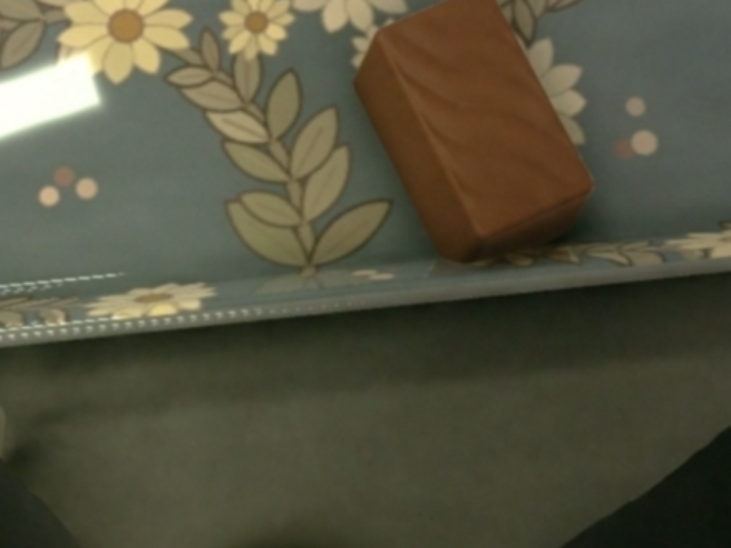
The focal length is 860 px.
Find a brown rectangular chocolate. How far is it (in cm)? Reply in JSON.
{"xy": [471, 66], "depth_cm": 11.8}
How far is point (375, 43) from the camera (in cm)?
11.9
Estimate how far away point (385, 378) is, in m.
0.134
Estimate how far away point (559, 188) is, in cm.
11.6
